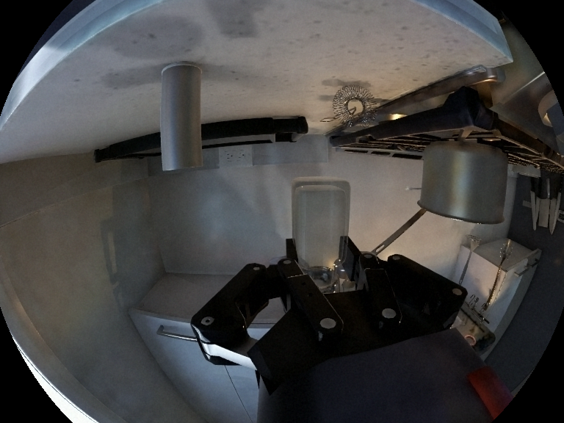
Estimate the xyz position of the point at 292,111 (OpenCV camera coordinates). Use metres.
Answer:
(0.018, -0.165, 0.313)

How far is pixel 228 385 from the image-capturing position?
57.3cm

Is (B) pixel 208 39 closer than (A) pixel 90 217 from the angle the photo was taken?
Yes

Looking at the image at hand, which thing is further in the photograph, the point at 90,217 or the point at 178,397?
the point at 178,397

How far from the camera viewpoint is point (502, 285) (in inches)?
19.67

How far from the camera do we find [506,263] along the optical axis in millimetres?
576

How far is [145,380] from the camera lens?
0.451m

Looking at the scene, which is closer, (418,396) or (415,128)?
(418,396)

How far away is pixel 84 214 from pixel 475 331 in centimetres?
148.7

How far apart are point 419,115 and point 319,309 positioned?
22.1cm

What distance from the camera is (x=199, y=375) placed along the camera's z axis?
55.9 cm

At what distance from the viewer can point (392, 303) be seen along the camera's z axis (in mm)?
71

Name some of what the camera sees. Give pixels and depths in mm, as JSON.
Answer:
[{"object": "metal canister", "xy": [178, 84], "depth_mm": 111}, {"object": "metal saucepan", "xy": [457, 189], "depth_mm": 203}, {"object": "clear glass container", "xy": [328, 197], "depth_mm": 128}]

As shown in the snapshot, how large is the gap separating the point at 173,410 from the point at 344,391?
1.123 metres

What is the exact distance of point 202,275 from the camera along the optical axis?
30.95 inches

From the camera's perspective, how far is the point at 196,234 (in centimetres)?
75.3

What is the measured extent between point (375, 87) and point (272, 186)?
557 millimetres

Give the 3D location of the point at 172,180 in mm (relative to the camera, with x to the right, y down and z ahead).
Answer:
(-416, -118, 696)
